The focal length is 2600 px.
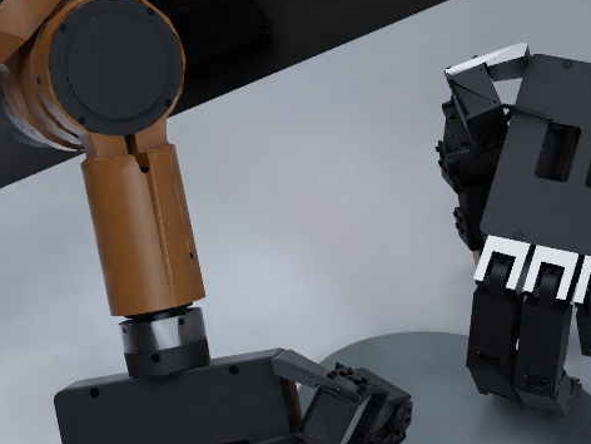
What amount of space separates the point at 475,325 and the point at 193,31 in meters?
0.888

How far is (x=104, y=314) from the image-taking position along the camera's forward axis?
1.683m

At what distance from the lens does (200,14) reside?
2.374m

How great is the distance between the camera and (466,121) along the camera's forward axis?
1.530 metres

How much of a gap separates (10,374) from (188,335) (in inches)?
12.31

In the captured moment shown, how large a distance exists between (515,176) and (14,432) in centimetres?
35.4

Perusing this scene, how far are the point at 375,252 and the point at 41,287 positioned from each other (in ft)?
0.722

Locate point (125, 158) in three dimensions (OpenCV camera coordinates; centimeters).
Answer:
(-8.8, -3.3, 135.0)

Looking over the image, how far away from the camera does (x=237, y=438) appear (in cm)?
136.3

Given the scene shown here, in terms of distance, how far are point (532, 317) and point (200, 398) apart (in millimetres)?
235

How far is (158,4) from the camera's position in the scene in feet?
7.628

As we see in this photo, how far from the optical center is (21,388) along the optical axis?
164.1 cm

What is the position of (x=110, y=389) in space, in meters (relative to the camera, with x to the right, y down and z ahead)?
(-0.098, 0.089, 1.375)

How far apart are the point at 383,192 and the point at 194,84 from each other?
23.94 inches

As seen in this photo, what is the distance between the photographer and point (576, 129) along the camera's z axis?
153.9 cm

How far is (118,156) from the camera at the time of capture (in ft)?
4.473

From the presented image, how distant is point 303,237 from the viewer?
5.657 ft

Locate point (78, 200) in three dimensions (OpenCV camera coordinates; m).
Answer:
(-0.147, -0.015, 1.756)
